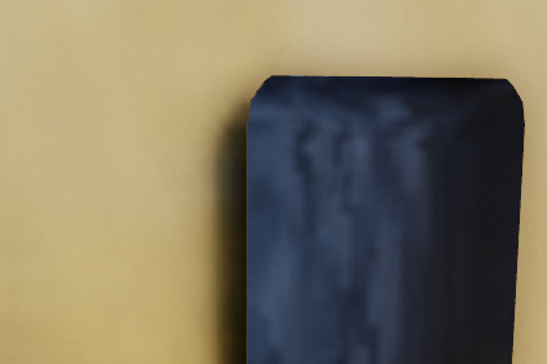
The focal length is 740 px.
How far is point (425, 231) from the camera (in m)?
0.101
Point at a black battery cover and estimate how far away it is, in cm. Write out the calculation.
Location: (401, 209)
Endpoints: (246, 286), (515, 286)
Span in the image = 515 - 246 = 269 px
Real span ≈ 3.7 cm
Depth = focal length · real span / span in the image = 740 · 3.7 / 269 = 10.2 cm
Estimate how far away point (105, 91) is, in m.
0.091
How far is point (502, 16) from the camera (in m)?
0.101
